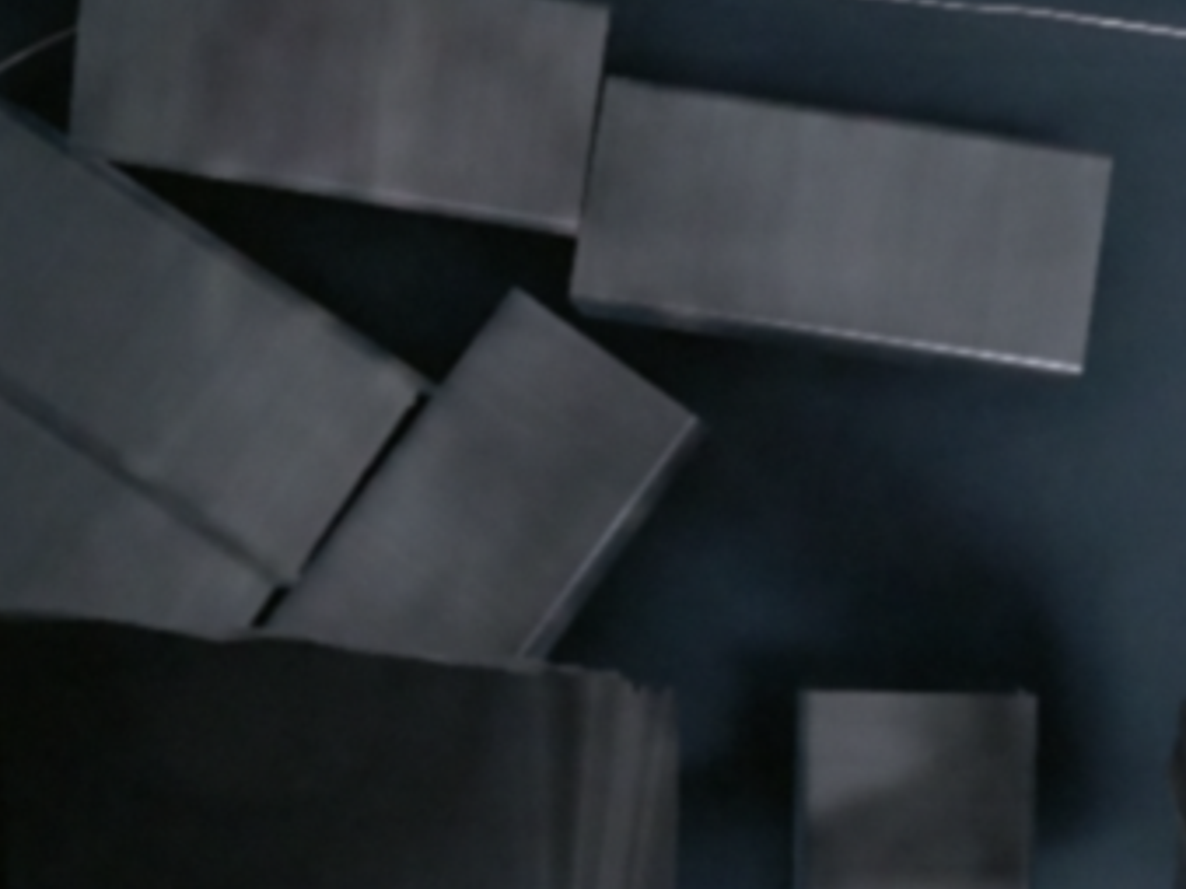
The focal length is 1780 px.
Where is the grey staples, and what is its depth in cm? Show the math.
Pixel: (253, 85)
Edge pixels: (77, 32), (594, 118)
Apparent span = √((594 − 77)² + (118 − 32)²) = 524 px
True span ≈ 2.8 cm
Distance = focal length × true span ÷ apparent span = 1780 × 2.8 ÷ 524 = 9.5 cm
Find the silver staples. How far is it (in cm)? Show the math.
Pixel: (967, 215)
Edge pixels: (587, 195), (1094, 270)
Apparent span = √((1094 − 587)² + (270 − 195)²) = 513 px
True span ≈ 2.8 cm
Distance = focal length × true span ÷ apparent span = 1780 × 2.8 ÷ 513 = 9.7 cm
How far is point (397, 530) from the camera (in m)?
0.10
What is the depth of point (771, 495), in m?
0.10
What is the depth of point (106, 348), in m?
0.10
